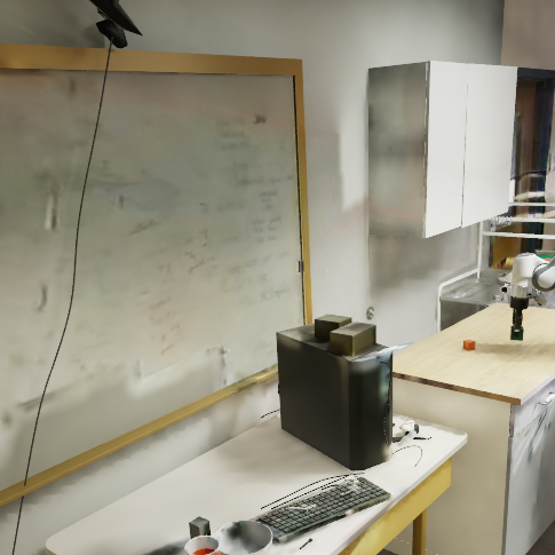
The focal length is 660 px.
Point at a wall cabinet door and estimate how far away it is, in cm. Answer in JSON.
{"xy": [477, 196], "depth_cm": 341.8}
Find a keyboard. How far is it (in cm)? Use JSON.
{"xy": [316, 517], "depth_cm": 203.9}
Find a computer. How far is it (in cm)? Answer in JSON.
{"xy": [324, 410], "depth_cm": 240.7}
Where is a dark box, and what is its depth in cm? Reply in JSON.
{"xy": [347, 338], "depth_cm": 223.5}
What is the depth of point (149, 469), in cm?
240.4
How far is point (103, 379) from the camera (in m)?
2.164
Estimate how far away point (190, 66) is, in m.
2.203
